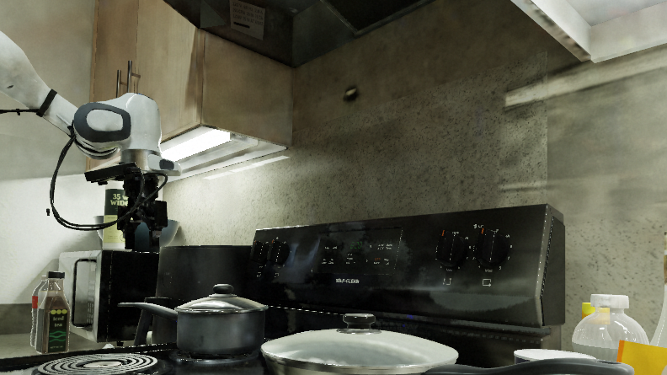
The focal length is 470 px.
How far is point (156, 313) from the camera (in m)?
1.025
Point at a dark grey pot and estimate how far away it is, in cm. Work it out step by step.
Pixel: (226, 329)
Endpoints: (188, 352), (191, 312)
Size in pixels = sqrt((191 - 188)**2 + (352 - 312)**2) = 40 px
Physical size ~ 7.7 cm
Distance = focal length * physical size / size in pixels = 470 * 7.7 / 40 = 90.5 cm
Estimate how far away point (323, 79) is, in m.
1.254
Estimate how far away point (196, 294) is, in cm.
115.7
